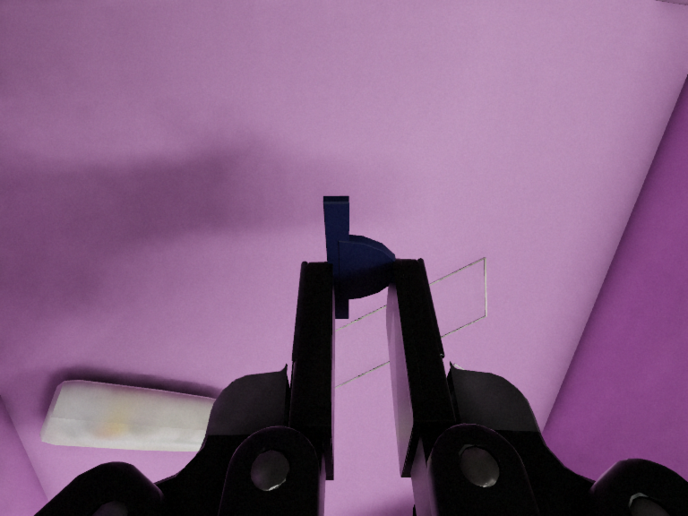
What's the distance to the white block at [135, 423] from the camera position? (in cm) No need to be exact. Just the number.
20
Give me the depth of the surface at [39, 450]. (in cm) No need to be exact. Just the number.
22
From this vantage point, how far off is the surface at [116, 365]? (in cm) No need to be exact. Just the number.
21
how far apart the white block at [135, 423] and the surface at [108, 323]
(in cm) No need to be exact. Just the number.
5
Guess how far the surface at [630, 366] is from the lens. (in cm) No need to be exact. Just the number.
30
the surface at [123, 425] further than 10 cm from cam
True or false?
true
